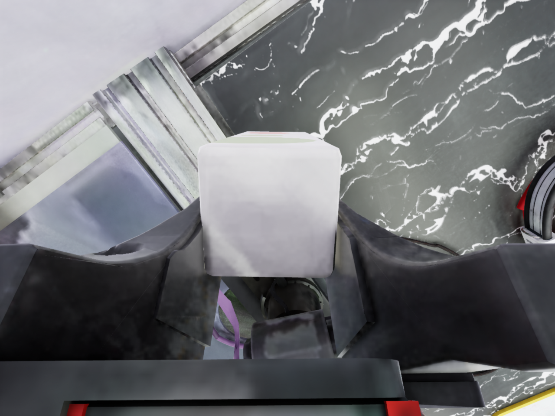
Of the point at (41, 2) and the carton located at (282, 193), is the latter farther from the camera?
nope
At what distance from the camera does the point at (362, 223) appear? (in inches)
Maybe 3.9 in.
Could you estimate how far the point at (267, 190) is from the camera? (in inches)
Looks like 3.7 in.
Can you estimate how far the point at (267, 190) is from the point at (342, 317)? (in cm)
Looks like 5.0 cm.
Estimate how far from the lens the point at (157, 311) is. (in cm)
That's 6.7 cm.
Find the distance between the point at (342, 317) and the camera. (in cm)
I'd say 10.6 cm.
